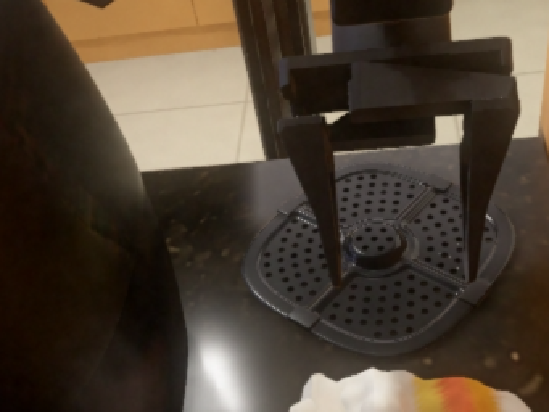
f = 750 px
Please estimate how far the perforated basket tray at [383, 266] lies from the point at [493, 181]. A rough figure will do.
16 cm

What's the straight distance from the point at [36, 94] over to the point at [300, 284]? A rough figure will do.
25 cm

What's the front-to-back distance from the point at [36, 94] to the point at [308, 79], relative to the camera? A rough figure will do.
7 cm

Let me know the depth of the perforated basket tray at [383, 266]. A rough figure will do.
48 cm

I'd like the distance from the camera to the point at [382, 49]. A rough figure will do.
33 cm

